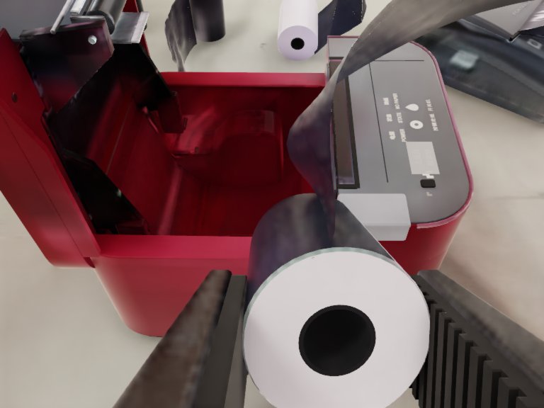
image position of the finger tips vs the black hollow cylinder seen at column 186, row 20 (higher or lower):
lower
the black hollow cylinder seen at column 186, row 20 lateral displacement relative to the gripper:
left: 0.08 m
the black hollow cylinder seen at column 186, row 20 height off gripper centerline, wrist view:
up: 0.13 m
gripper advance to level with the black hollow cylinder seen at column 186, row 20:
0.32 m
